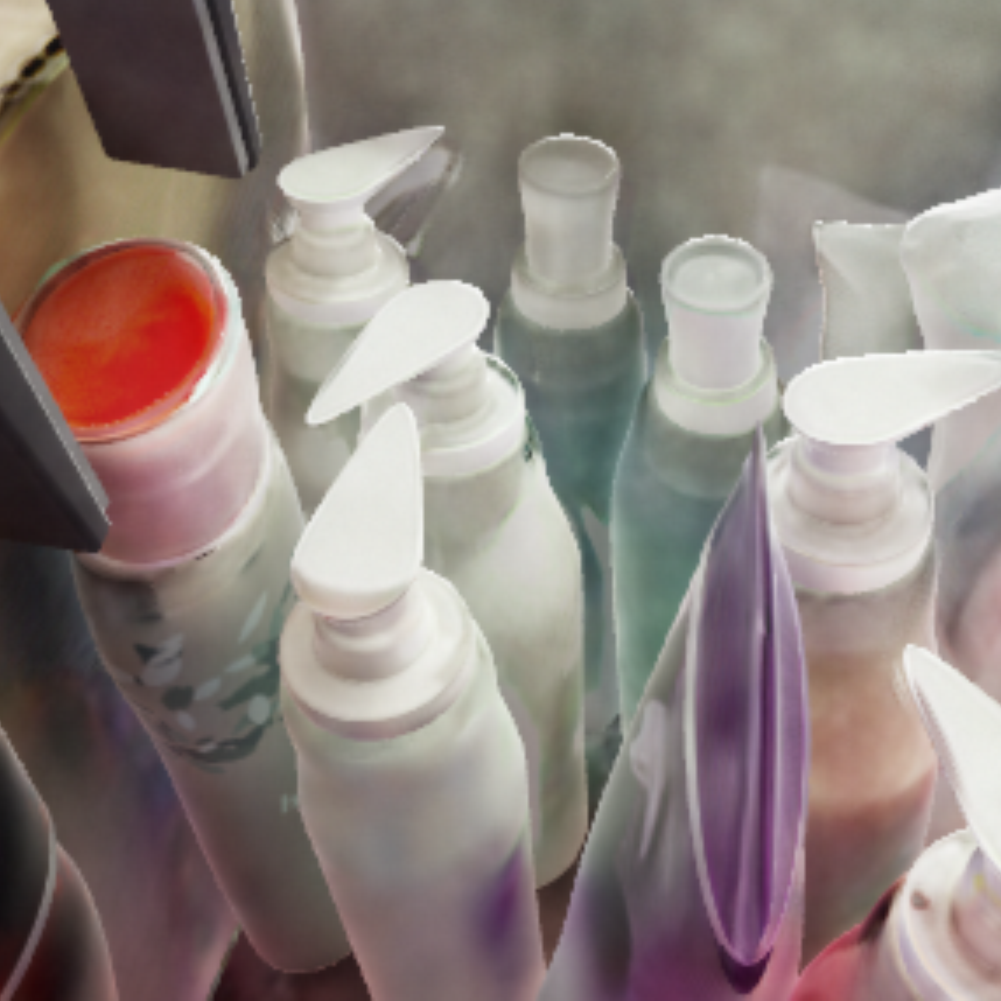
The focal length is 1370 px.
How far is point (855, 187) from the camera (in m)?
0.283
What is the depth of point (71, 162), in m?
0.201
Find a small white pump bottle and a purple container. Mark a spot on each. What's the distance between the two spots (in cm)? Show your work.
Small white pump bottle: pixel (414, 855), depth ≈ 22.5 cm
Purple container: pixel (670, 855), depth ≈ 18.5 cm
Offset across the image ≈ 4.4 cm
Depth offset = 22.5 − 18.5 = 4.0 cm
Distance = √(offset across the image² + depth offset²) = √(4.4² + 4.0²) = 5.9 cm
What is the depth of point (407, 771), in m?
0.208
